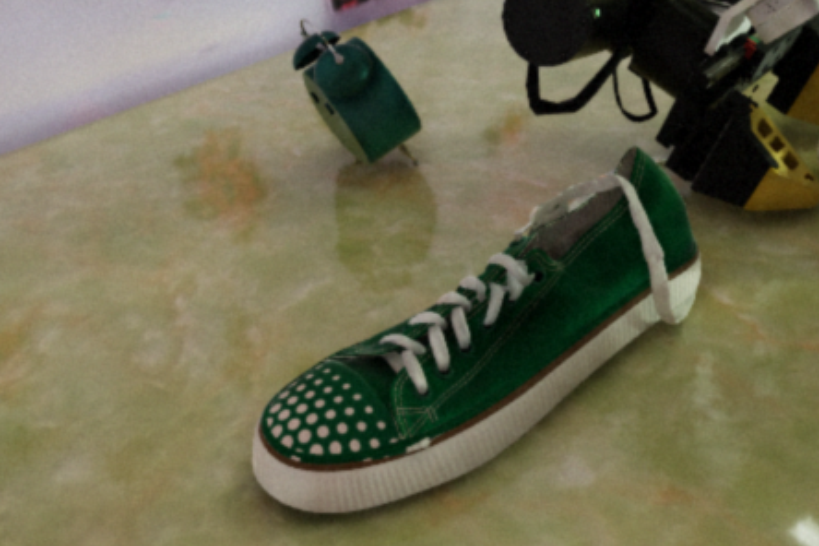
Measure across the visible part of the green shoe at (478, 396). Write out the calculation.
Real size ≈ 7.5 cm
Edge pixels: (425, 310), (510, 446)
Apparent size = sqrt((510 - 425)^2 + (446 - 310)^2) = 160 px
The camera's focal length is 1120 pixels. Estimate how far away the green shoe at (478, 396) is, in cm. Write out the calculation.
Depth = focal length * real size / apparent size = 1120 * 7.5 / 160 = 52.5 cm
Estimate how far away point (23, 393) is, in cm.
63.3
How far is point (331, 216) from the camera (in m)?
0.752
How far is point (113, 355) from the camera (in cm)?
65.1
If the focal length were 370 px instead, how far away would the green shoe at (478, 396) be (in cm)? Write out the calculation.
Depth = focal length * real size / apparent size = 370 * 7.5 / 160 = 17.3 cm
